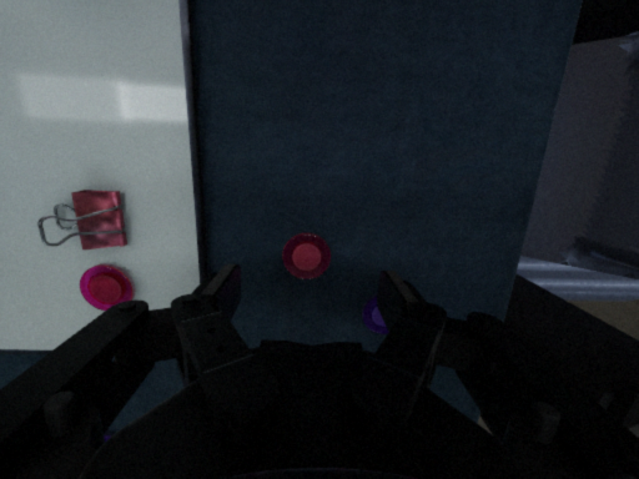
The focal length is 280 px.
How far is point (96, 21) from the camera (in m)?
0.140
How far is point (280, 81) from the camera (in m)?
0.155
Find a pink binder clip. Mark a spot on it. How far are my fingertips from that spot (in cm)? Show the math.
Where the fingertips would meet: pixel (310, 282), depth ~ 15.3 cm
Pink binder clip: pixel (101, 233), depth ~ 15.9 cm
Ahead = object depth - fingertip depth = 15.9 - 15.3 = 0.6 cm
Right of the fingertips ~ -11.8 cm
Down from the fingertips ~ -2.7 cm
Straight-line distance = sqrt(ahead**2 + right**2 + down**2) = sqrt(0.6**2 + (-11.8)**2 + (-2.7)**2) = 12.1 cm
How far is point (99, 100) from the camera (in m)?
0.149
